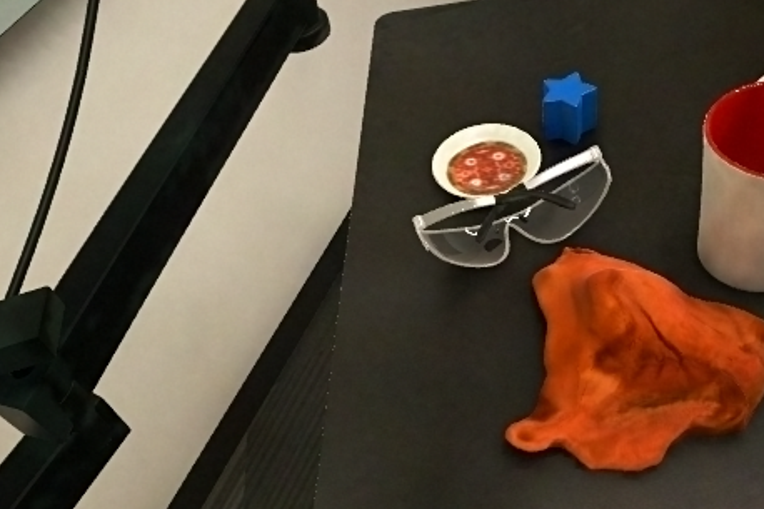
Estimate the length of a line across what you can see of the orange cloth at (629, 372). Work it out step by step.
Physical size ≈ 12.6 cm
Edge pixels: (545, 346), (753, 412)
Apparent size = √((753 − 545)² + (412 − 346)²) = 218 px
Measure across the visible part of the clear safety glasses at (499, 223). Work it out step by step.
Physical size ≈ 14.0 cm
Edge pixels: (430, 251), (612, 179)
Apparent size = √((612 − 430)² + (251 − 179)²) = 196 px
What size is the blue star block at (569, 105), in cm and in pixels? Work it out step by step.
Physical size ≈ 5.3 cm
Edge pixels: (569, 75), (569, 141)
Apparent size = 141 − 75 = 66 px
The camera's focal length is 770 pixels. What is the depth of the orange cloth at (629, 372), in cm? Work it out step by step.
Distance from the camera = focal length × physical size / apparent size = 770 × 12.6 / 218 = 44.5 cm
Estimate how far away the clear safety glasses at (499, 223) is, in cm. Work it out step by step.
Distance from the camera = focal length × physical size / apparent size = 770 × 14.0 / 196 = 55.0 cm
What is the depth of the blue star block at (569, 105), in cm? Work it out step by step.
Distance from the camera = focal length × physical size / apparent size = 770 × 5.3 / 66 = 61.8 cm
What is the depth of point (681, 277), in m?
0.53
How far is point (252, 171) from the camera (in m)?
1.35
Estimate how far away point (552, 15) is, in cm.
75.2
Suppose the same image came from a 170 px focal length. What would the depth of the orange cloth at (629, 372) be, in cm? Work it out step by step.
Distance from the camera = focal length × physical size / apparent size = 170 × 12.6 / 218 = 9.8 cm
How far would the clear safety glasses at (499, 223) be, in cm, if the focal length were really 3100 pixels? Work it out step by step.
Distance from the camera = focal length × physical size / apparent size = 3100 × 14.0 / 196 = 221.4 cm
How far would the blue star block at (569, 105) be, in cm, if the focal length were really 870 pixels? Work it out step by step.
Distance from the camera = focal length × physical size / apparent size = 870 × 5.3 / 66 = 69.9 cm
